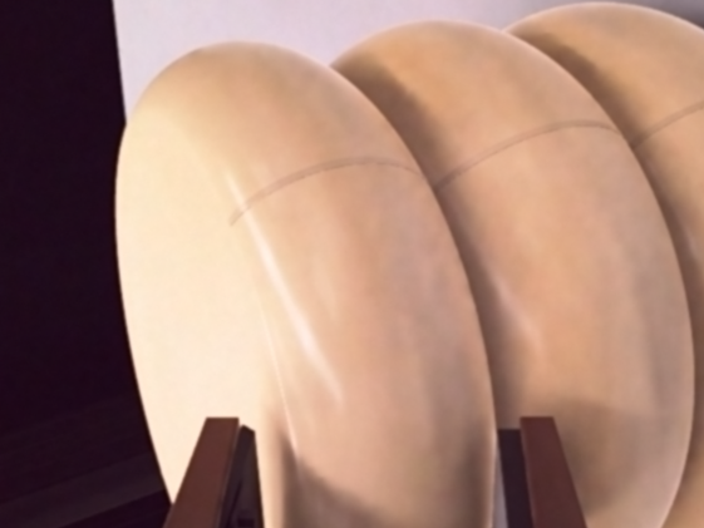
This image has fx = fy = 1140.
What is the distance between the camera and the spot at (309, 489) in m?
approx. 0.142 m
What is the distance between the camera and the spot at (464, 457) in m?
approx. 0.143 m
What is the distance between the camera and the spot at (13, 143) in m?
approx. 1.501 m
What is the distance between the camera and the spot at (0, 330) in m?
approx. 1.687 m
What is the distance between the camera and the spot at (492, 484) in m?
approx. 0.152 m
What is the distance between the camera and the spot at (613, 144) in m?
approx. 0.160 m
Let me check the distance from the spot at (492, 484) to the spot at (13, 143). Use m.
approx. 1.437 m
